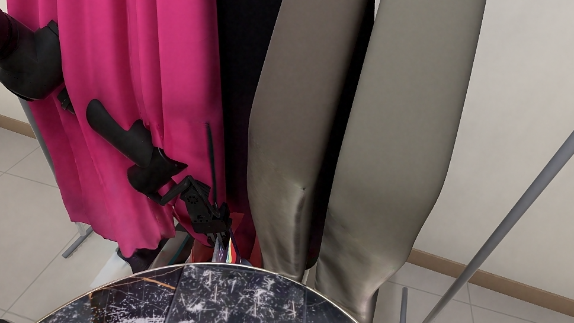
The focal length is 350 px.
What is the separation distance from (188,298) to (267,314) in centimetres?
15.4

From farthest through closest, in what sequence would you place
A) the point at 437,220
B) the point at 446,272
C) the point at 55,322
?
the point at 446,272 → the point at 437,220 → the point at 55,322

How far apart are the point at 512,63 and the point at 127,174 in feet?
3.592

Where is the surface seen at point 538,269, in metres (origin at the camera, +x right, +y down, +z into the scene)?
(1.056, 0.453, 1.480)

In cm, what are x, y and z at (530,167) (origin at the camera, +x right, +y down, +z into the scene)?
(84.3, 2.1, 122.2)

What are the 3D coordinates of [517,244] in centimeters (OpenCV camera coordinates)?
(93.9, 33.8, 143.7)

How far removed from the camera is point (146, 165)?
2.191 feet

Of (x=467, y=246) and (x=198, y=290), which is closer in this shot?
(x=198, y=290)

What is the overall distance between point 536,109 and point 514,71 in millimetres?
153

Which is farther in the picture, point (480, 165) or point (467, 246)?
point (467, 246)

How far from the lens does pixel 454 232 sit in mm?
1503

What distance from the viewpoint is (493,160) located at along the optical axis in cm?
125.0

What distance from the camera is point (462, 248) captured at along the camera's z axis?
60.68 inches

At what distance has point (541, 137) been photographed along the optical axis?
114.8 centimetres

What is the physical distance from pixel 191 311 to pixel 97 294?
0.596ft

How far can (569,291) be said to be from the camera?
1498 millimetres

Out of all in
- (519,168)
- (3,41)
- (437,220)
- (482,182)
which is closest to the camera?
(3,41)

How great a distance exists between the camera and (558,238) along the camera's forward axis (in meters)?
1.359

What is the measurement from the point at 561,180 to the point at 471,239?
1.377 feet

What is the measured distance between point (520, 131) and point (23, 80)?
1.329m

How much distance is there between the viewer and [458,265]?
1.596 metres

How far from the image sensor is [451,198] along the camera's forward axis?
4.604ft

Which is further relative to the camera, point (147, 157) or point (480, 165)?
point (480, 165)
